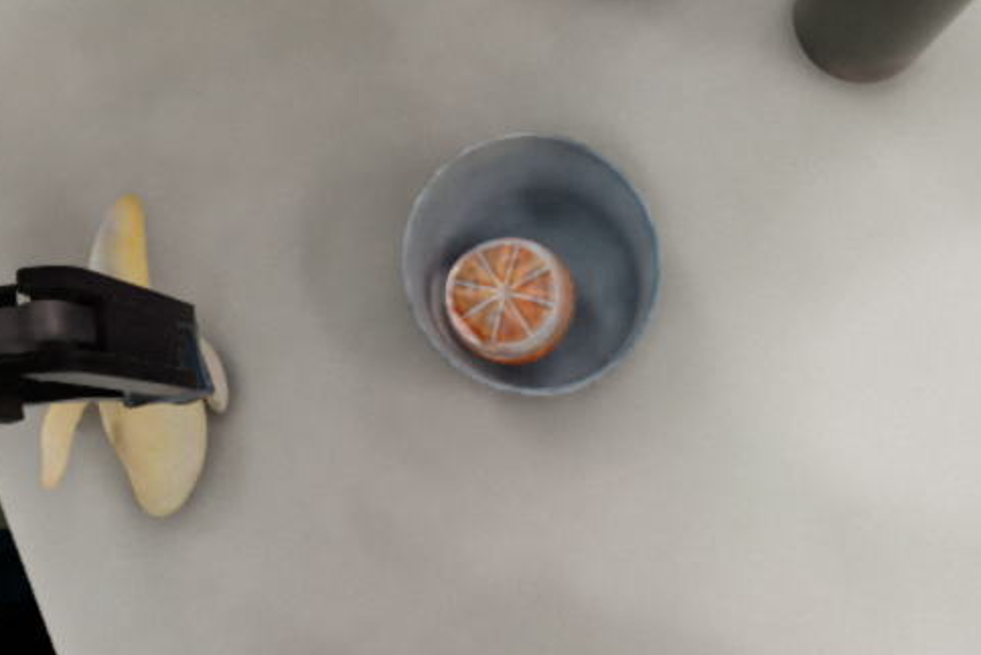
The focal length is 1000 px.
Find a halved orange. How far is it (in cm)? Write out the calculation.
Pixel: (521, 297)
Opposite edges: (464, 253), (557, 346)
Size in pixels = sqrt((557 - 464)**2 + (346 - 253)**2) = 132 px
Actual size ~ 5.7 cm
Depth = focal length * actual size / size in pixels = 1000 * 5.7 / 132 = 43.2 cm
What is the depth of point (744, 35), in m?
0.494
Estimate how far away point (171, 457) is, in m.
0.427
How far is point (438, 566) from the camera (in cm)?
46.4
